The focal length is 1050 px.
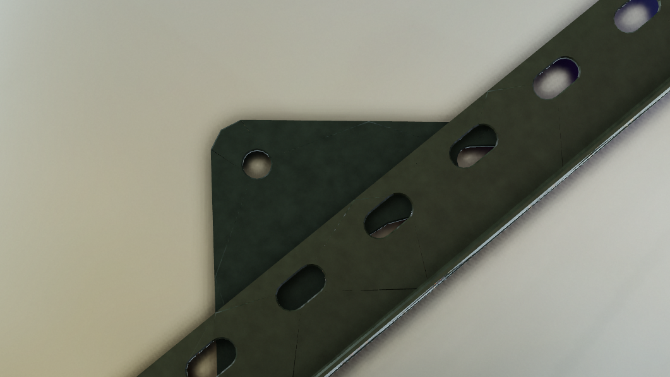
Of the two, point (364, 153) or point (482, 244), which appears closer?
point (482, 244)

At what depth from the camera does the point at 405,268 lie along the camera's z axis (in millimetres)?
227

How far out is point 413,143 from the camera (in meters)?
0.234

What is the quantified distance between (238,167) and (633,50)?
9.3 centimetres

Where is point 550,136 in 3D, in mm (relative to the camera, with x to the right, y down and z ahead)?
(48, -12, 233)

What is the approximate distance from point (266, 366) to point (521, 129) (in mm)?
77

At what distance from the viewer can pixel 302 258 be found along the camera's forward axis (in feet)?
0.746

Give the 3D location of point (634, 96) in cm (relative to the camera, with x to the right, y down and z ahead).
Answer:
(6.7, -2.0, 23.6)

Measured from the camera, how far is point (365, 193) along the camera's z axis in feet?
0.757

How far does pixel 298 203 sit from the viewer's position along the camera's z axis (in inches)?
9.12

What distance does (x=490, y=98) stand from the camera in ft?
0.771

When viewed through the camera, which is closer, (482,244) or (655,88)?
(482,244)

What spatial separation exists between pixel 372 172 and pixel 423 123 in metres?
0.016

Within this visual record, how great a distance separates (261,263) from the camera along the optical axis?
229mm

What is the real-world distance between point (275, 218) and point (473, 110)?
1.98 inches

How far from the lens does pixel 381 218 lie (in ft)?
0.758

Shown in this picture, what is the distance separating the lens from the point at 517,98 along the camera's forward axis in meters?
0.235

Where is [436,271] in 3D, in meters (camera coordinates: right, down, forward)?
(0.022, 0.018, 0.227)

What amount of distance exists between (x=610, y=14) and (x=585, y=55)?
0.46 inches

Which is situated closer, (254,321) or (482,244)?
(482,244)
